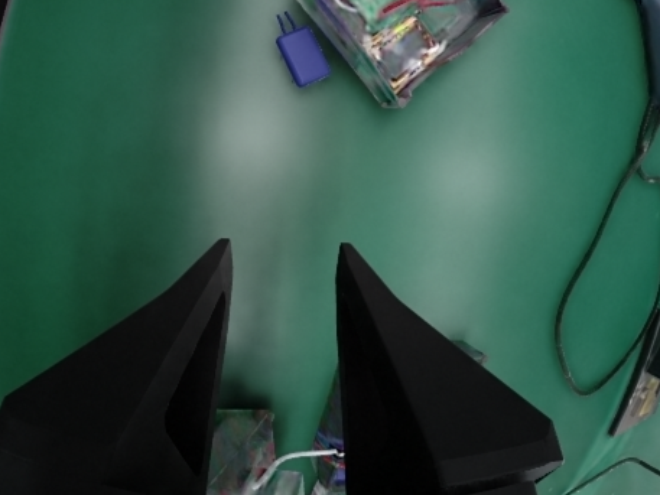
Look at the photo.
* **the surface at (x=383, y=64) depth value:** 18 centimetres
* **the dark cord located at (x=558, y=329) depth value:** 26 centimetres
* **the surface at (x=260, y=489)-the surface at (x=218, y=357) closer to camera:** The surface at (x=218, y=357)
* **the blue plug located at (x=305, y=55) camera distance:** 17 centimetres
